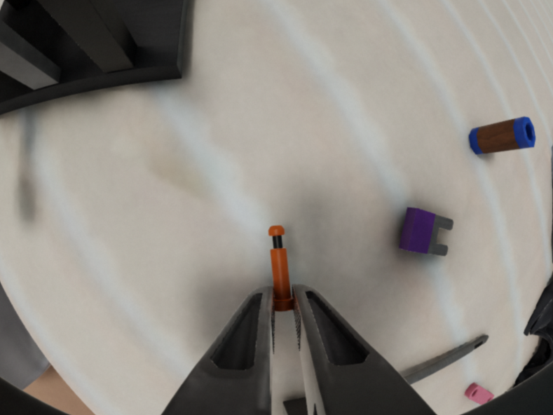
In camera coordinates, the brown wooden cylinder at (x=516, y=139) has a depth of 0.11 meters.
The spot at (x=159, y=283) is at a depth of 0.12 meters.
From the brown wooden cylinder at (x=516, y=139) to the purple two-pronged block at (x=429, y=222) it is 0.08 meters.
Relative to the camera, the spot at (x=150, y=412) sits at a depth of 0.12 meters.
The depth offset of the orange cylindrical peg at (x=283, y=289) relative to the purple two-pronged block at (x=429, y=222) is -0.04 meters.
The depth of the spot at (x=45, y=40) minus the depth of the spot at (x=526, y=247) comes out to -0.09 meters.
